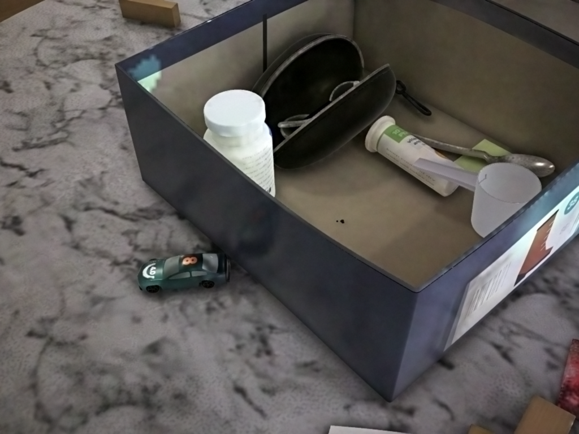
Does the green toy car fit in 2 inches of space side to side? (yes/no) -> Yes.
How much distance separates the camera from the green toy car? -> The depth is 19.1 inches.
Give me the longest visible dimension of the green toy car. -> Estimated 2.8 inches.
